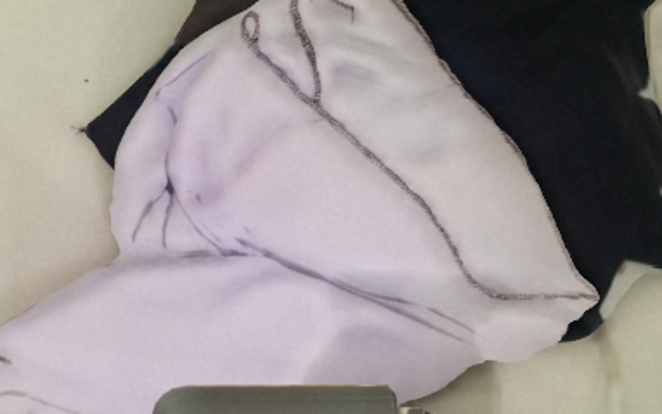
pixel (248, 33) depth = 70.5 cm
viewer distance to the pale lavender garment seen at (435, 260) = 65.8 cm
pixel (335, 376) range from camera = 66.6 cm
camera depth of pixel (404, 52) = 68.9 cm
